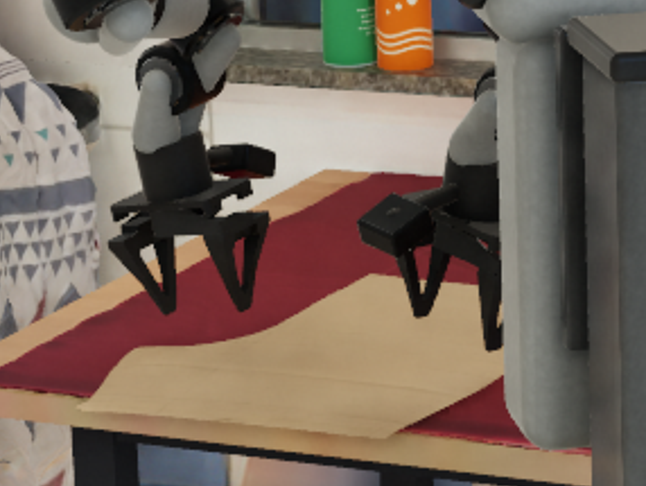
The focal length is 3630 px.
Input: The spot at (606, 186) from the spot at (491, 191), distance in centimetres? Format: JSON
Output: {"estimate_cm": 44}
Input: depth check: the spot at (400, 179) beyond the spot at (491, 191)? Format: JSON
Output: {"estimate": true}
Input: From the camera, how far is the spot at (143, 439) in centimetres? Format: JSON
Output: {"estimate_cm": 299}
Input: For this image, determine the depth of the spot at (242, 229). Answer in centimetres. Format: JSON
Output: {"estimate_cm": 290}
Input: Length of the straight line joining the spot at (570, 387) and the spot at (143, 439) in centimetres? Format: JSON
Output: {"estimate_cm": 63}
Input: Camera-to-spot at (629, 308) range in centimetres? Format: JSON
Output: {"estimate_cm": 230}
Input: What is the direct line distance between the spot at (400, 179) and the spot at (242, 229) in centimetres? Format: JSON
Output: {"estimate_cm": 64}
